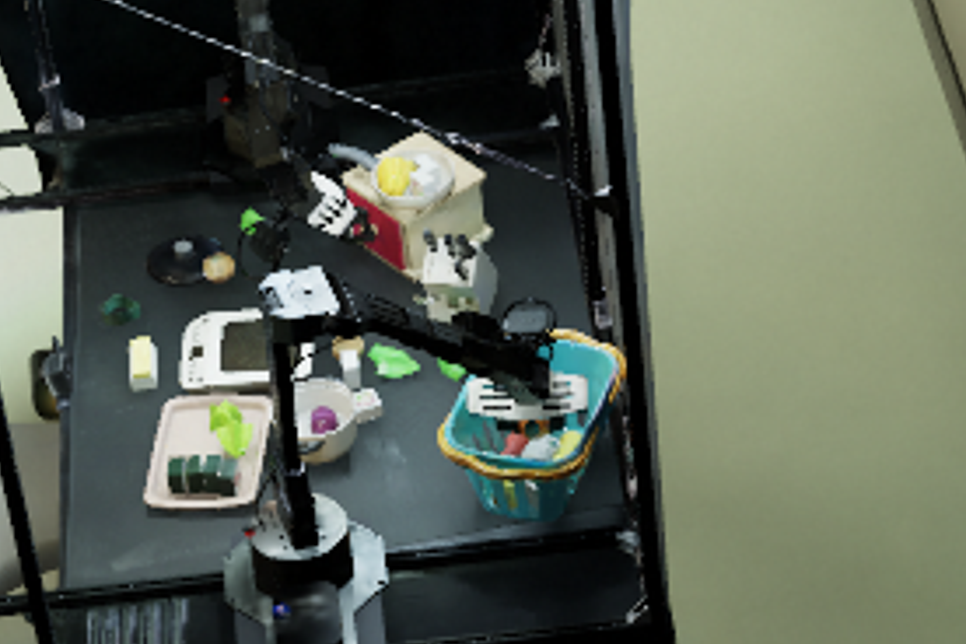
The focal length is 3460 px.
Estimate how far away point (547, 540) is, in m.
4.403
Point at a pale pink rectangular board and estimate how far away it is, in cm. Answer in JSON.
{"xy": [173, 435], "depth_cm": 468.6}
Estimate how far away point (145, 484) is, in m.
4.622
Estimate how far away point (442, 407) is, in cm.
465.7
